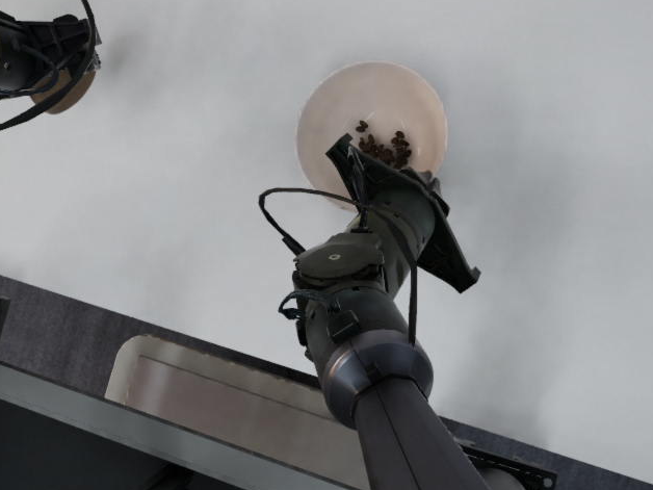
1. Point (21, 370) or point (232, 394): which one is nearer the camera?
point (21, 370)
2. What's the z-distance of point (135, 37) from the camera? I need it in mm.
730 millimeters
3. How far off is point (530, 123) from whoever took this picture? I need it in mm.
652 millimeters
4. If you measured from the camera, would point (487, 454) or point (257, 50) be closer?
point (487, 454)
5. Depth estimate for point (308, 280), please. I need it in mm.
366 millimeters
